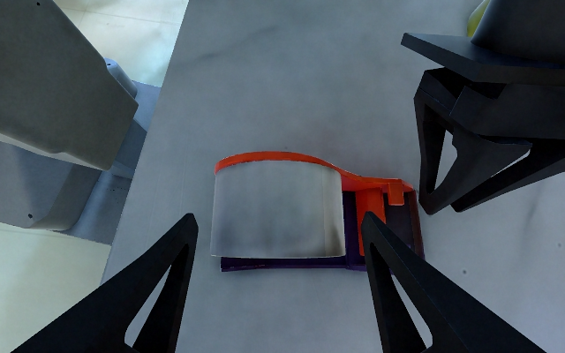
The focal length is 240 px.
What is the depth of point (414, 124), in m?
0.247
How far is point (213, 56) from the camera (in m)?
0.250
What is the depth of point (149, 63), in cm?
109.9
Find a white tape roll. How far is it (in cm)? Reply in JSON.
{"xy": [270, 229], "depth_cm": 12.1}
